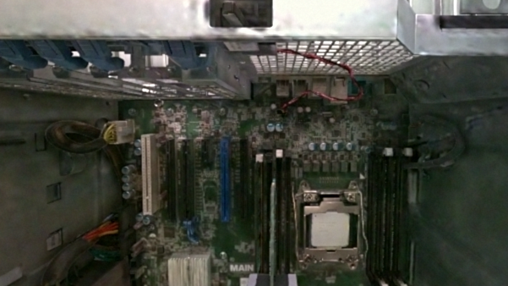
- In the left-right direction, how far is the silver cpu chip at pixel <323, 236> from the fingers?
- 5.1 cm right
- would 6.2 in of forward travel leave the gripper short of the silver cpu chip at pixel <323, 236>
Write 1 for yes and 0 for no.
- 0
